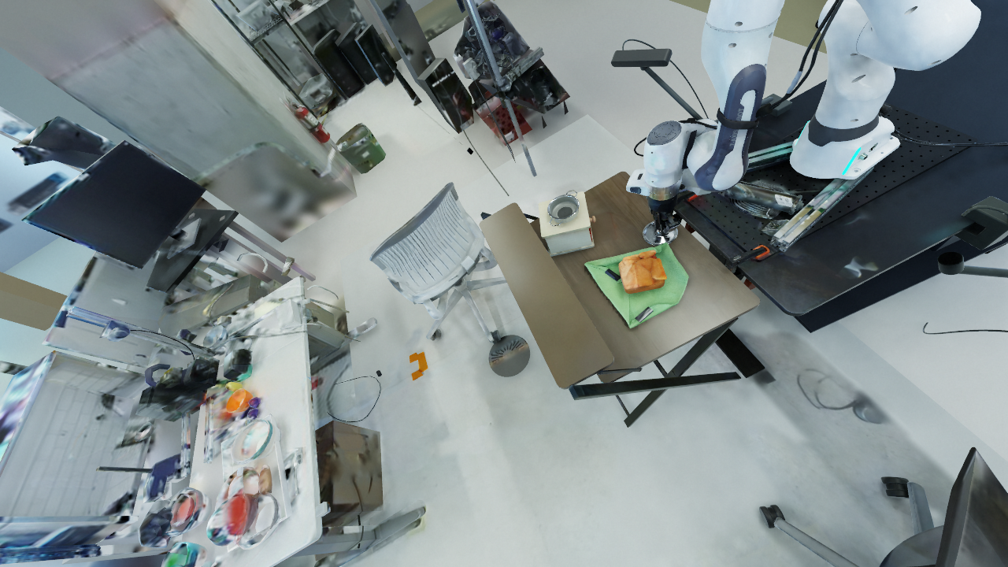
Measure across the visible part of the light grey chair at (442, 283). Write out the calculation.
Real size ≈ 41.0 cm
Edges: (416, 303), (489, 250)
Size in the image = √((489 − 416)² + (303 − 250)²) = 90 px
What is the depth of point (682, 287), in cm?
95.6
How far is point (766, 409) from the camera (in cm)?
133.3
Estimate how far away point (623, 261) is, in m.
0.993
